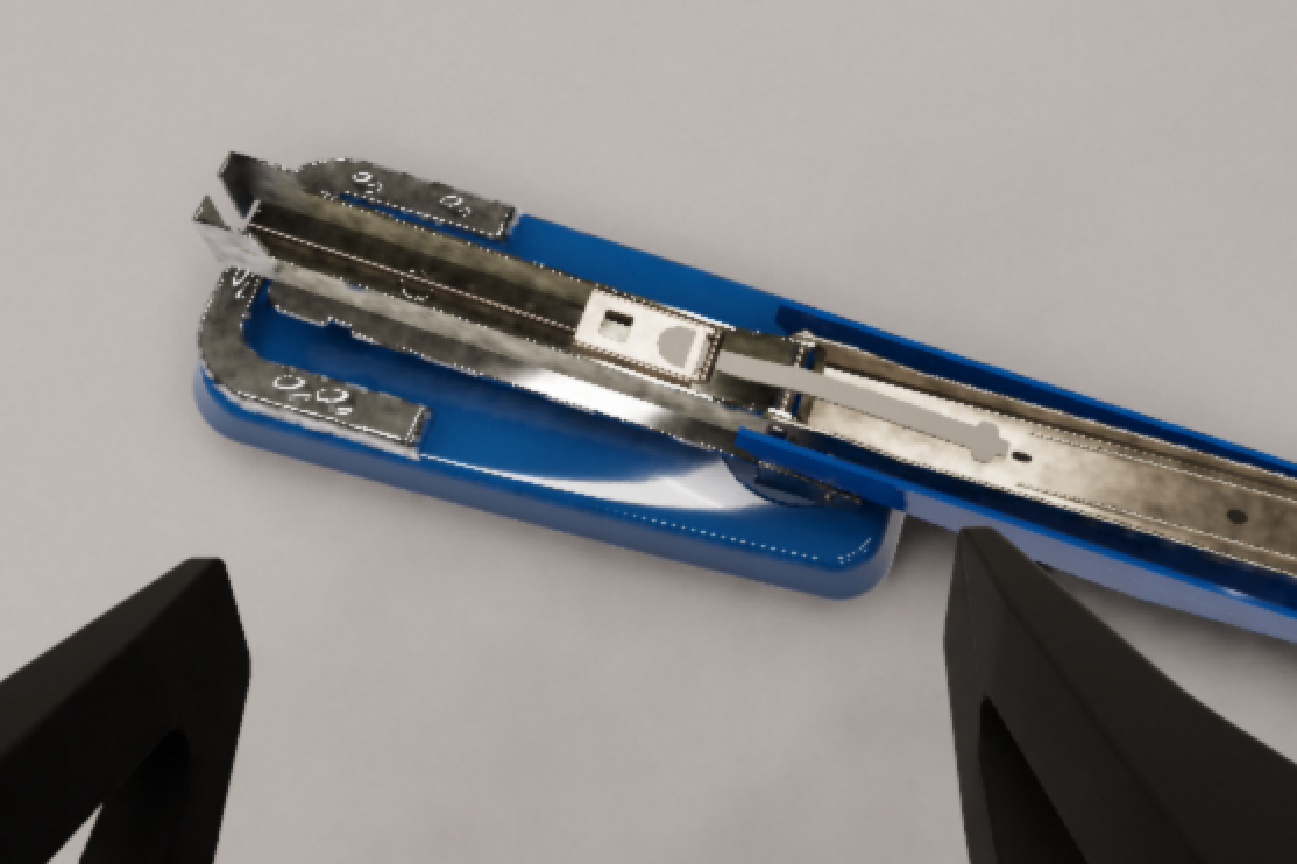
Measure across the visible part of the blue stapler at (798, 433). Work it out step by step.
True size ≈ 5.0 cm
Endpoints: (757, 581), (833, 314)
Apparent size = √((833 - 757)² + (581 - 314)²) = 278 px
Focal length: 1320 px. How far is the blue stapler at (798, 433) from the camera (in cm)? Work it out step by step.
Depth = focal length × true size / apparent size = 1320 × 5.0 / 278 = 23.7 cm
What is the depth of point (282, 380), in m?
0.235
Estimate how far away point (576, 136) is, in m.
0.277
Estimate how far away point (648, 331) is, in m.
0.223
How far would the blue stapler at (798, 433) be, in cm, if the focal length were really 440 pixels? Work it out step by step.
Depth = focal length × true size / apparent size = 440 × 5.0 / 278 = 7.9 cm
